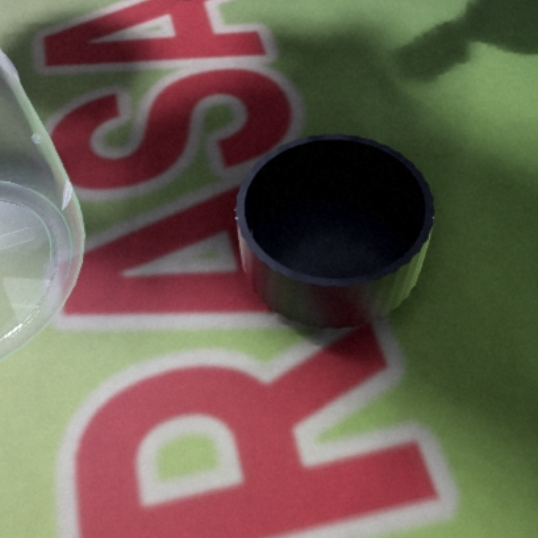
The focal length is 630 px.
[request] What's the grasp width for the black cap located at (372, 212)? Answer in a sentence.
[reply] The real-world width of the black cap located at (372, 212) is close to 38 millimetres.
[request] Please report the distance between the lens and the black cap located at (372, 212). Answer in a sentence.
[reply] The distance from the camera to the black cap located at (372, 212) is 147 millimetres.
